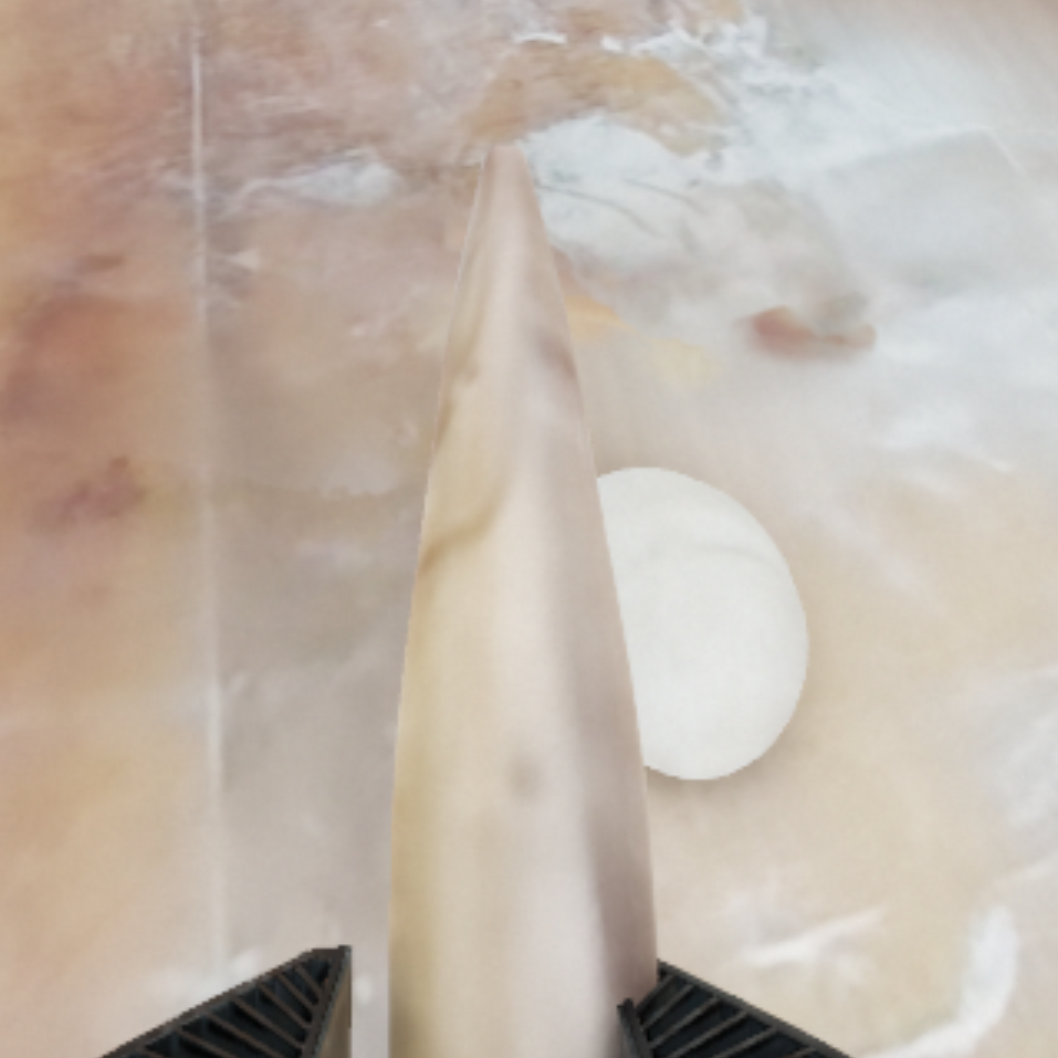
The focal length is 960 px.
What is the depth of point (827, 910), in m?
0.196
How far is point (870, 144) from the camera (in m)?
0.321
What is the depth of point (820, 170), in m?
0.314
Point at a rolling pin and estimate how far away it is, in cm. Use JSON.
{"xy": [548, 764], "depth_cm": 11.1}
